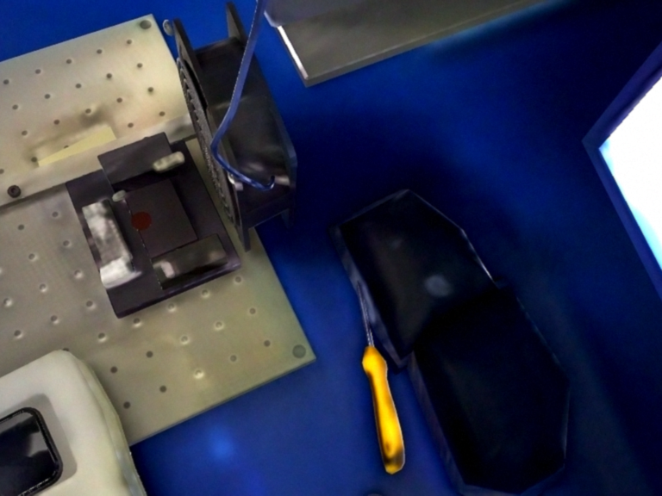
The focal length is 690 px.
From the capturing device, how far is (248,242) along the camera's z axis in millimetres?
483

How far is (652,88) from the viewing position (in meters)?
0.408

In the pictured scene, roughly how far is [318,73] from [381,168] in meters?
0.097

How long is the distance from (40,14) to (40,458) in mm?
382

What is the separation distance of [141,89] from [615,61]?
1.351ft

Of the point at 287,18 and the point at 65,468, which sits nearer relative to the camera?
the point at 65,468

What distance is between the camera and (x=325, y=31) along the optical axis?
1.940 feet

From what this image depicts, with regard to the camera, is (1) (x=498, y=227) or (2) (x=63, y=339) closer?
(2) (x=63, y=339)

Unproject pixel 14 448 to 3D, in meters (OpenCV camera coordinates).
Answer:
(-0.187, 0.118, 0.400)

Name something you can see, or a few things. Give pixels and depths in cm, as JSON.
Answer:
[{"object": "black angular box", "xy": [417, 285], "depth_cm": 48.6}, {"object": "black fixture", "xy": [146, 238], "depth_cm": 48.2}, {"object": "orange screwdriver", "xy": [390, 430], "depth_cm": 45.6}]

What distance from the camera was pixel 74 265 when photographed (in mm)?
489

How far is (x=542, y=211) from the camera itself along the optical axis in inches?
21.96

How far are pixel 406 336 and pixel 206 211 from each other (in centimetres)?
17.1

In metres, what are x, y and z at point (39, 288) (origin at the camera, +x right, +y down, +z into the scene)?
(-0.206, 0.028, 0.480)

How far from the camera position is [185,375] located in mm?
467

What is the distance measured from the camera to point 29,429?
0.405 meters

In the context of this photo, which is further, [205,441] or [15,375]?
[205,441]

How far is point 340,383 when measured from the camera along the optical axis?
0.487 m
